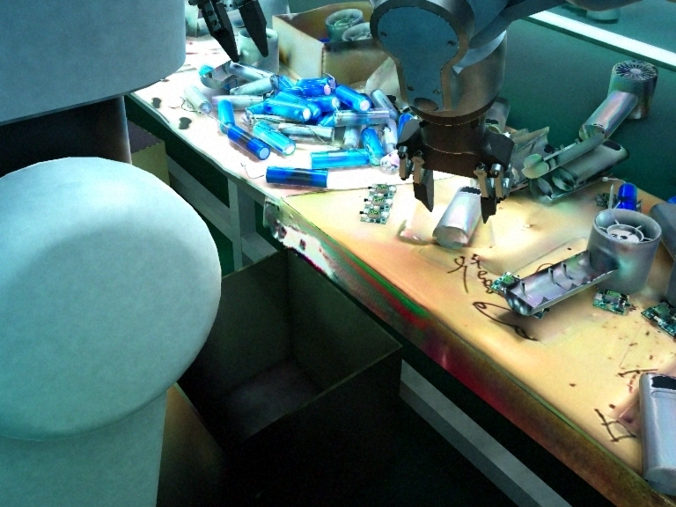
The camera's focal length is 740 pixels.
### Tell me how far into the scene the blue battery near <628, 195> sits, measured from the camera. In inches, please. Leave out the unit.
28

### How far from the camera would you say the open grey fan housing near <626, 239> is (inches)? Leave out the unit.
25

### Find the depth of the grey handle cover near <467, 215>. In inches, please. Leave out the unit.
27

